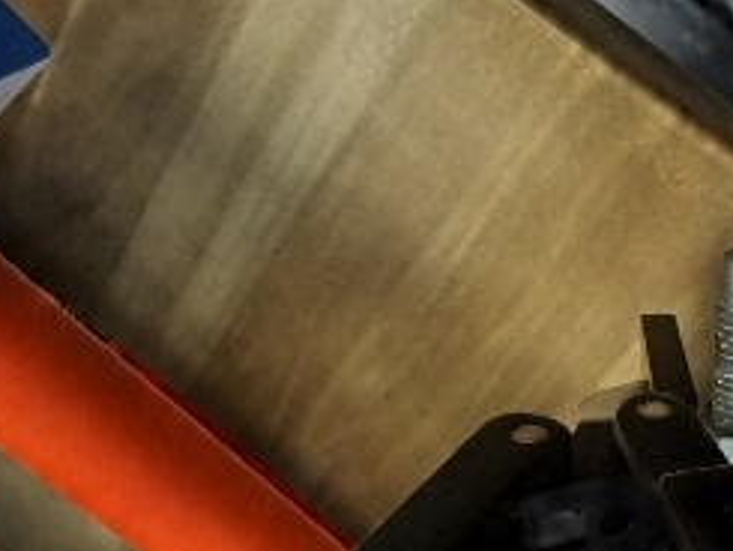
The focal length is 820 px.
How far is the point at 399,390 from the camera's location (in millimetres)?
206

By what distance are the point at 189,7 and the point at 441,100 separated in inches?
1.97

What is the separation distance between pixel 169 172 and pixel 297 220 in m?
0.028

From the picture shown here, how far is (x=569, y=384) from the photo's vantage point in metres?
0.194

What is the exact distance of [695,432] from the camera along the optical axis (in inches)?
4.15

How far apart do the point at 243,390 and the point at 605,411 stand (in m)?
0.112

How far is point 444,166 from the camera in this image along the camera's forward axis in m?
0.174

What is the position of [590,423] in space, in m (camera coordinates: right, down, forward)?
(0.035, 0.023, 0.123)

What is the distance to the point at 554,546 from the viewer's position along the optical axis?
114 mm

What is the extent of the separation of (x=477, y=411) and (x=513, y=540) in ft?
0.291

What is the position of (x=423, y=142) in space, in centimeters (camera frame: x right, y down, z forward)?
(1.3, -2.8, 17.3)

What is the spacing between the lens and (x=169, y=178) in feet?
0.626

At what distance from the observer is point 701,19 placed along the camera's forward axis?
834mm

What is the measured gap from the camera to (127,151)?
7.48 inches

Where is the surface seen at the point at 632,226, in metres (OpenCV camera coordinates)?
(0.058, -0.011, 0.170)

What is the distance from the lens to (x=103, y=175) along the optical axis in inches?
7.65
